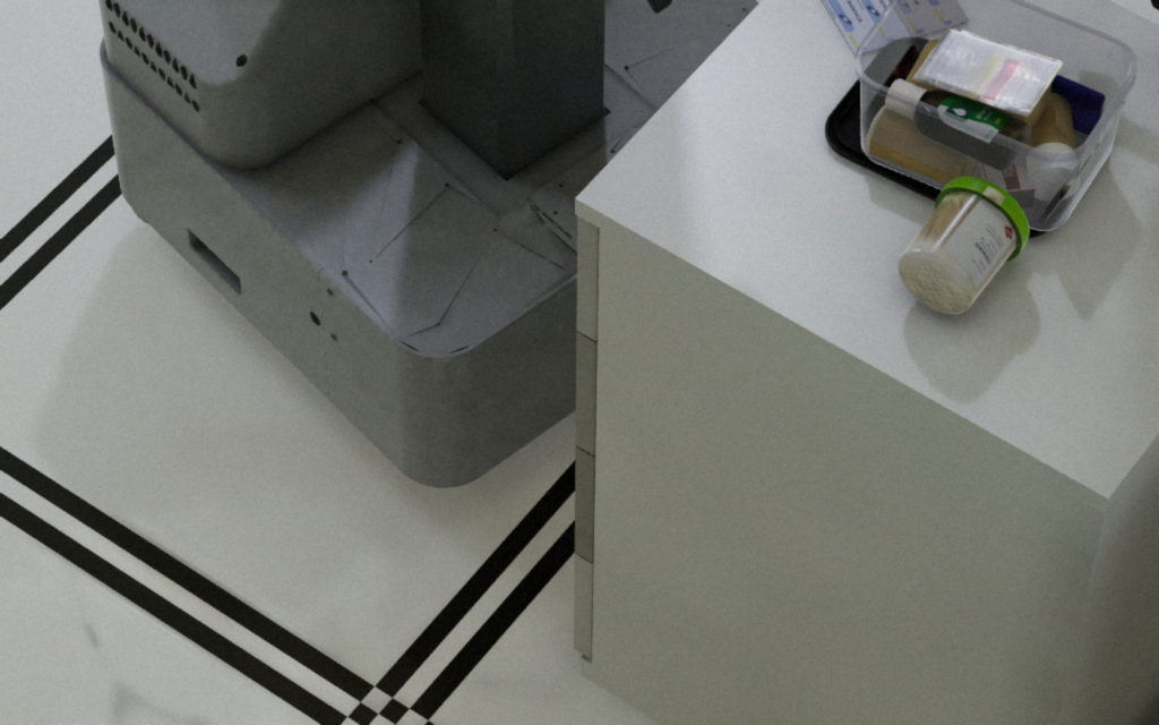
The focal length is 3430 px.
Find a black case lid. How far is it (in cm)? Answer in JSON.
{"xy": [838, 135], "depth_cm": 250.7}
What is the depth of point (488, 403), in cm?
295.6
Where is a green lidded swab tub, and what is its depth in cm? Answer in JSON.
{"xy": [966, 231], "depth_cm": 237.9}
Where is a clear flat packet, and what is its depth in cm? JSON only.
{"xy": [995, 83], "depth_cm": 245.2}
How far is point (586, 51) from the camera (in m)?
2.95
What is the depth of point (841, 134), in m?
2.51
